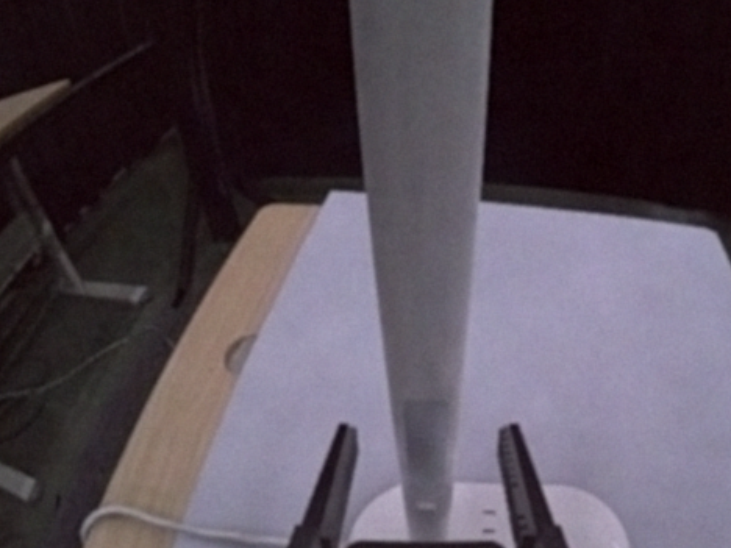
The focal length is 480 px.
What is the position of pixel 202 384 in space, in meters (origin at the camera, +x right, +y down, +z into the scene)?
(-0.155, 0.100, 0.425)

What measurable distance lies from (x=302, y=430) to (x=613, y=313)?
30.4 cm

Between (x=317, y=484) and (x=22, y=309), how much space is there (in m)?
1.934

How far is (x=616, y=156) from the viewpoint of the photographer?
3.801 ft

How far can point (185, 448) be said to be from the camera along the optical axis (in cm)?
37.5

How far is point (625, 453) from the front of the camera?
306 mm

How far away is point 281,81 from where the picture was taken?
1.266 m

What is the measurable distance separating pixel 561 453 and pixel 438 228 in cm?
30.2

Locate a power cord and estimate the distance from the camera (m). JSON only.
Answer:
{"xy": [256, 540], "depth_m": 0.278}

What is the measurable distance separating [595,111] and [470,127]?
124.0cm

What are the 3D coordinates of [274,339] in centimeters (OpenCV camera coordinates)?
(-8.4, 5.9, 43.1)

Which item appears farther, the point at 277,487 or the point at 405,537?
the point at 277,487

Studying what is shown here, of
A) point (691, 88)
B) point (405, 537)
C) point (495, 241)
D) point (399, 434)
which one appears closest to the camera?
point (399, 434)

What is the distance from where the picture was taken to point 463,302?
9.9cm

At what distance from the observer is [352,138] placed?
1.347m

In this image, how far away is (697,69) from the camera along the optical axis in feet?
3.061

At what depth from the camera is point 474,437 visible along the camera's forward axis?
33.7 cm

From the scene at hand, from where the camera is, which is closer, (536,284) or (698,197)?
(536,284)
